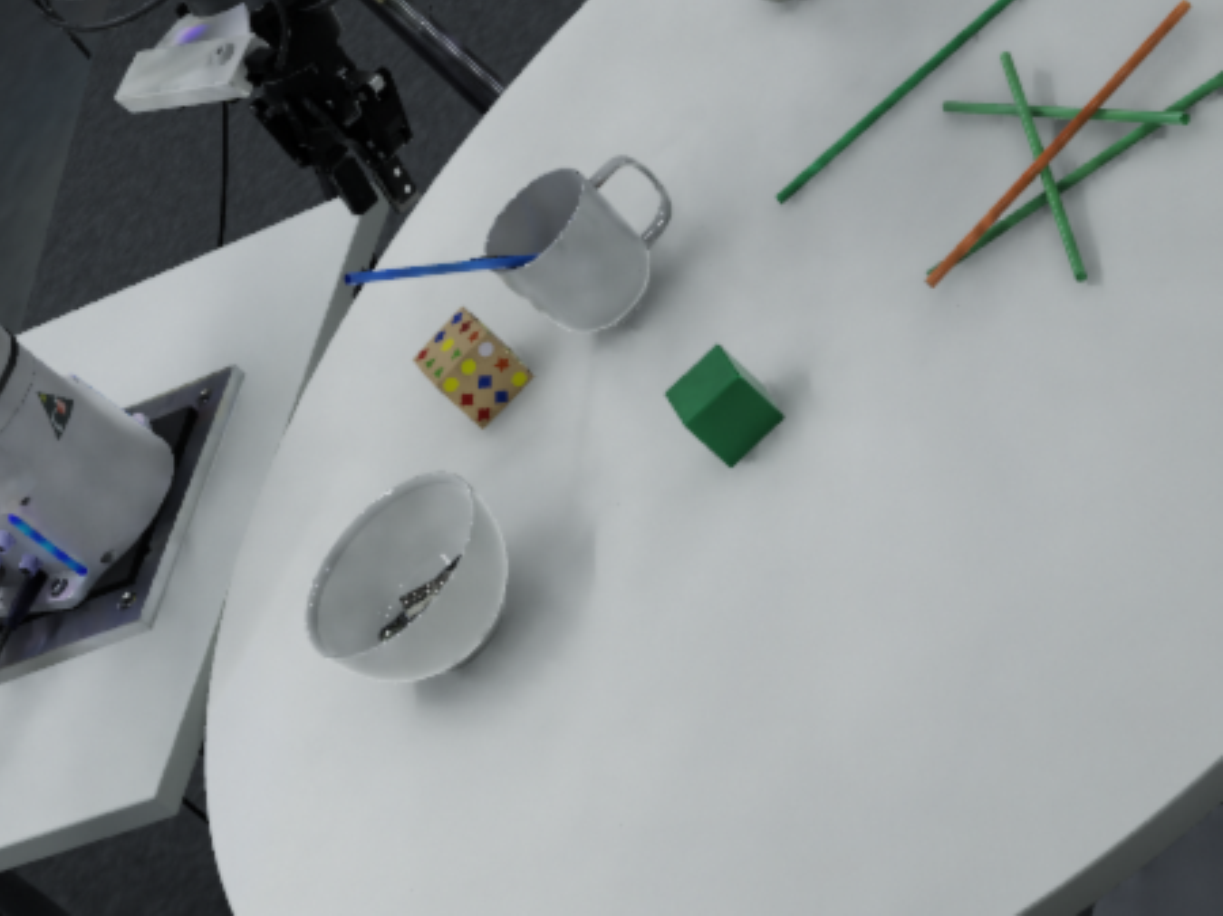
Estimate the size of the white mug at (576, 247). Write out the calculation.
True size: about 12.5 cm
Opposite edges: (533, 306), (641, 163)
Apparent size = sqrt((641 - 533)^2 + (306 - 163)^2) = 179 px
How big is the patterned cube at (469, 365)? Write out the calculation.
True size: about 7.2 cm
Opposite edges: (437, 333), (507, 403)
Apparent size = sqrt((507 - 437)^2 + (403 - 333)^2) = 99 px
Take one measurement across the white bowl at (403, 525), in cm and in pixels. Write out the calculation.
True size: about 14.5 cm
Opposite edges: (338, 665), (491, 512)
Apparent size = sqrt((491 - 338)^2 + (665 - 512)^2) = 216 px
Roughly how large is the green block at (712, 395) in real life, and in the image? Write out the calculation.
True size: about 6.9 cm
Opposite edges: (687, 370), (760, 442)
Apparent size = sqrt((760 - 687)^2 + (442 - 370)^2) = 103 px
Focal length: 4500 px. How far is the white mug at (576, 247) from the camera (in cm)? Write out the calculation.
Depth = focal length * true size / apparent size = 4500 * 12.5 / 179 = 314.2 cm
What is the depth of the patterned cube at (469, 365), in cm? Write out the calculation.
Depth = focal length * true size / apparent size = 4500 * 7.2 / 99 = 327.3 cm
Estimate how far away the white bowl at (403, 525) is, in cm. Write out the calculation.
Depth = focal length * true size / apparent size = 4500 * 14.5 / 216 = 302.1 cm
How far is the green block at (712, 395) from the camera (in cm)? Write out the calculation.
Depth = focal length * true size / apparent size = 4500 * 6.9 / 103 = 301.5 cm
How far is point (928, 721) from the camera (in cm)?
265.6
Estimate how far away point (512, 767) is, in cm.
293.2
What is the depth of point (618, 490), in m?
3.044
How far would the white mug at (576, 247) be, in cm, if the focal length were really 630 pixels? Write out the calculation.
Depth = focal length * true size / apparent size = 630 * 12.5 / 179 = 44.0 cm
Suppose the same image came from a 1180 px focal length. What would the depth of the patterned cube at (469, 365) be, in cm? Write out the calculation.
Depth = focal length * true size / apparent size = 1180 * 7.2 / 99 = 85.8 cm
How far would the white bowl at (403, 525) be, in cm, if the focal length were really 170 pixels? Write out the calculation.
Depth = focal length * true size / apparent size = 170 * 14.5 / 216 = 11.4 cm
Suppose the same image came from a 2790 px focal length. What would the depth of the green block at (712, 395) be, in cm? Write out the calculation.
Depth = focal length * true size / apparent size = 2790 * 6.9 / 103 = 186.9 cm
